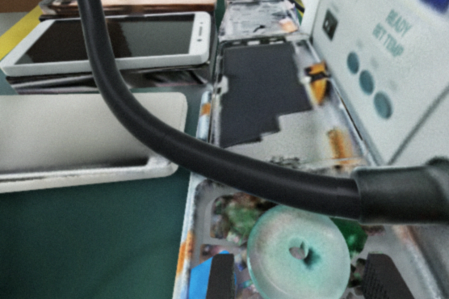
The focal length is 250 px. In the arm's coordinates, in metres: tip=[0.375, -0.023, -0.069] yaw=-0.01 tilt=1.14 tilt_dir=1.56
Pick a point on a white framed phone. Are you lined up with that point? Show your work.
White framed phone: pixel (177, 45)
Going straight down, the gripper lands at: (299, 283)
Gap right in the image ~ -0.079 m
Gap up in the image ~ 0.164 m
Image right, in the arm's axes = (cos(yaw), sin(yaw)) = (cos(-0.01), sin(-0.01)) = (1.000, -0.010)
Image up, in the arm's axes = (-sin(yaw), cos(yaw)) = (0.010, 1.000)
Move = gap right * image right + gap up * image up = -0.079 * (1.000, -0.010) + 0.164 * (0.010, 1.000) = (-0.077, 0.165) m
New position = tip + move = (0.375, -0.023) + (-0.077, 0.165) = (0.298, 0.142) m
Length of the move = sqrt((-0.077)**2 + 0.165**2) = 0.182 m
Lined up (within 0.02 m)? 0.182 >= 0.02, so no
